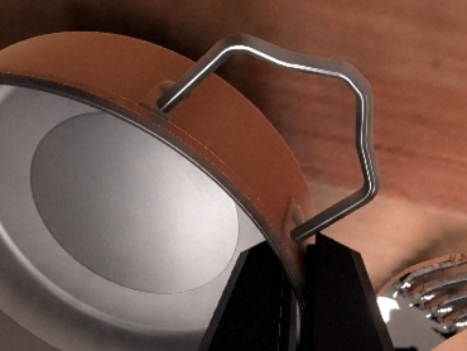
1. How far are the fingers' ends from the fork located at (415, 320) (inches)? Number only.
2.0
